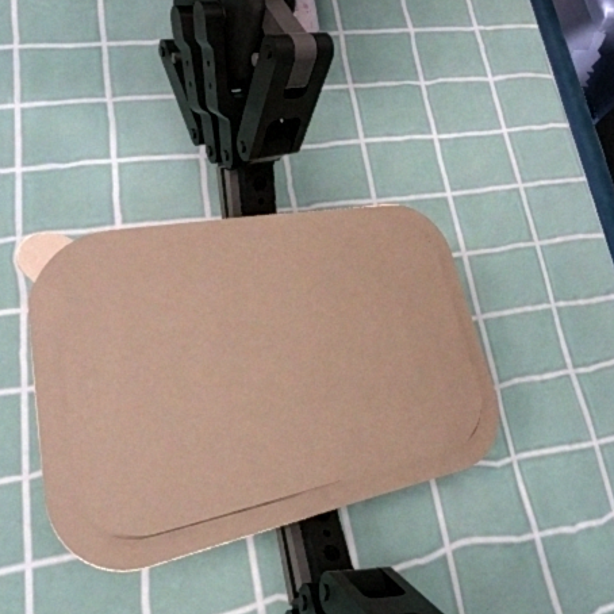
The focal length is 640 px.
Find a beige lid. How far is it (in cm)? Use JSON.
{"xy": [141, 338], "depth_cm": 24.2}
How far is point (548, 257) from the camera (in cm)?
39.0
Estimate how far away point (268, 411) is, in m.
0.249
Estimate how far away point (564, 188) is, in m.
0.409
